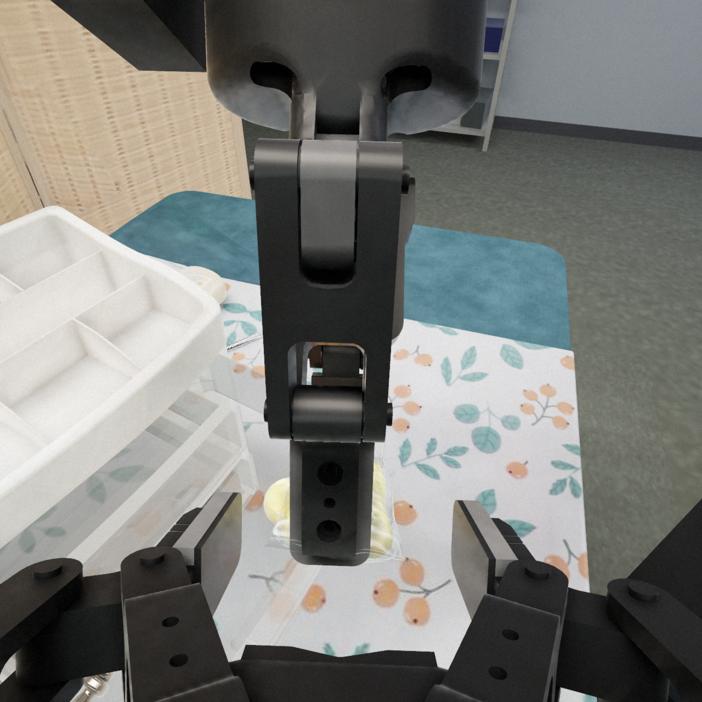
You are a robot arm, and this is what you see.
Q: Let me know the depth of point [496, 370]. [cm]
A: 58.9 centimeters
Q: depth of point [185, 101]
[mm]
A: 1290 millimeters
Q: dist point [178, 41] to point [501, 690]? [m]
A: 0.181 meters
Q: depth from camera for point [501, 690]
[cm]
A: 6.3 centimeters
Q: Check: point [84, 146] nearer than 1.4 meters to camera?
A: Yes
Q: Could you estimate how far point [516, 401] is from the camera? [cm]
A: 55.2 centimeters
